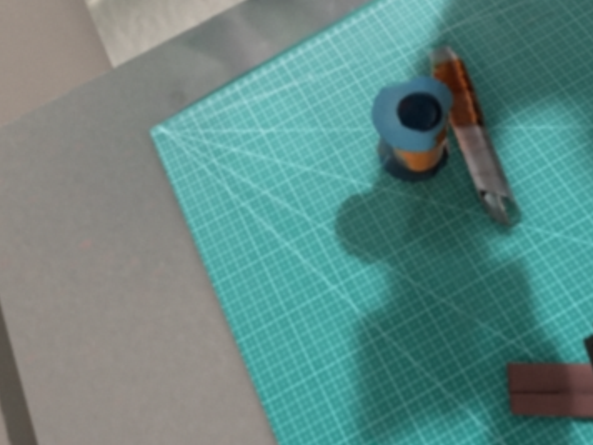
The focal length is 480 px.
Nearer to camera: pixel 395,22, or the copper grey cylinder located at 487,185?
A) the copper grey cylinder located at 487,185 B) pixel 395,22

A

Nearer to camera: pixel 270,139, or pixel 505,277?
A) pixel 505,277 B) pixel 270,139

A

Nearer to camera: the copper wire spool located at 417,102, or pixel 50,109?
A) the copper wire spool located at 417,102 B) pixel 50,109

A

What's the depth of pixel 552,37 in this frame?
A) 40.1cm B) 18.8cm C) 85.7cm

A

Work out how far pixel 214,434 is from the camera's viewpoint.
A) 38.8cm B) 14.8cm C) 9.2cm D) 24.0cm

A

How far from the copper wire spool located at 417,102 is the copper grey cylinder located at 487,185?
A) 18.4cm B) 86.9cm C) 40.0cm D) 8.5cm

D

What depth would a depth sensor at the camera report for pixel 350,419?
A) 36.8cm B) 84.0cm C) 55.6cm

A

I'd like to know the distance between pixel 214,434 and pixel 50,109.
A) 49.5cm B) 33.6cm

B

